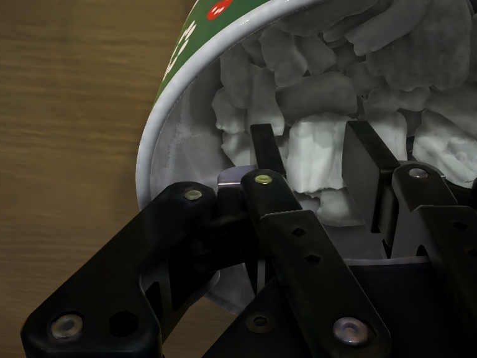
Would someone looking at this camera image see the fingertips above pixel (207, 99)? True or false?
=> False.
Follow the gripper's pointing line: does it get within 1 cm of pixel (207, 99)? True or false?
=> false
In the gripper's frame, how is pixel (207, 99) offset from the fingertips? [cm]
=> You'd move 3.4 cm to the left, 1.2 cm up and 1.8 cm forward.
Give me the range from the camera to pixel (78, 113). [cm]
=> I'd say 21.9 cm.
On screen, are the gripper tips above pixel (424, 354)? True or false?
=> True.
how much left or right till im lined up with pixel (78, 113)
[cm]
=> 9.2 cm to the left, more or less.
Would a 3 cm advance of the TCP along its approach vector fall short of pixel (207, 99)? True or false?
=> false
